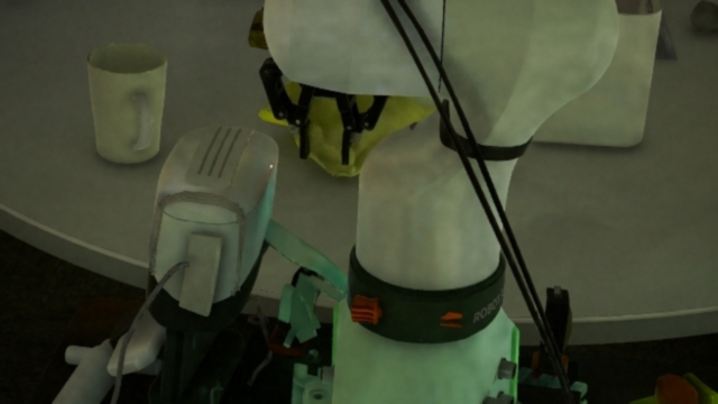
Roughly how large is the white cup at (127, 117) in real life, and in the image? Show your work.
Real span ≈ 12.7 cm
Endpoints: (127, 42), (127, 163)
Span in the image = 163 - 42 = 121 px
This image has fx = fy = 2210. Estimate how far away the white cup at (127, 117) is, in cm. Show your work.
Depth = focal length * real span / span in the image = 2210 * 12.7 / 121 = 232.0 cm
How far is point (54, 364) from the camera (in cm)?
189.6
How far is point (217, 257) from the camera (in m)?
1.70
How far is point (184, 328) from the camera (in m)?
1.74
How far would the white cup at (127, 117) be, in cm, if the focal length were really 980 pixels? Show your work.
Depth = focal length * real span / span in the image = 980 * 12.7 / 121 = 102.9 cm
